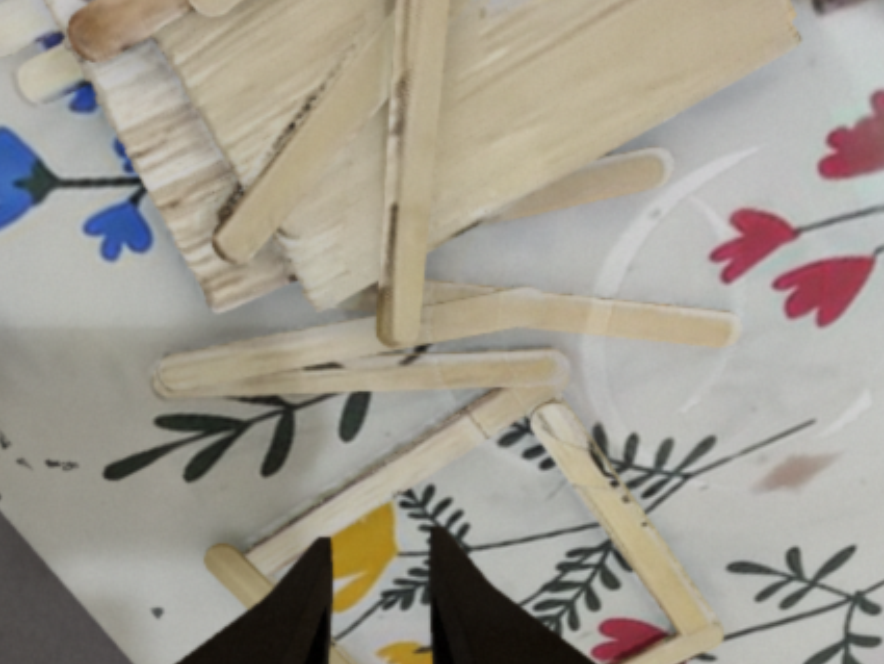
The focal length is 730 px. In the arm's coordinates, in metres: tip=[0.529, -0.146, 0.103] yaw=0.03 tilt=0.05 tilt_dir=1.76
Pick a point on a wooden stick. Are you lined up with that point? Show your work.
Wooden stick: at (398, 307)
Spot straight below the gripper: (385, 420)
Error right in the picture ≈ 0.003 m
Error up in the picture ≈ 0.045 m
Picture right, in the arm's axes = (cos(yaw), sin(yaw)) = (cos(0.03), sin(0.03)) = (1.000, 0.030)
Picture up, in the arm's axes = (-sin(yaw), cos(yaw)) = (-0.030, 1.000)
Move = error right * picture right + error up * picture up = 0.003 * (1.000, 0.030) + 0.045 * (-0.030, 1.000) = (0.002, 0.045) m
New position = tip + move = (0.529, -0.146) + (0.002, 0.045) = (0.531, -0.101) m
Length of the move = sqrt(0.002^2 + 0.045^2) = 0.045 m
Lined up (within 0.02 m)? 0.045 >= 0.02, so no
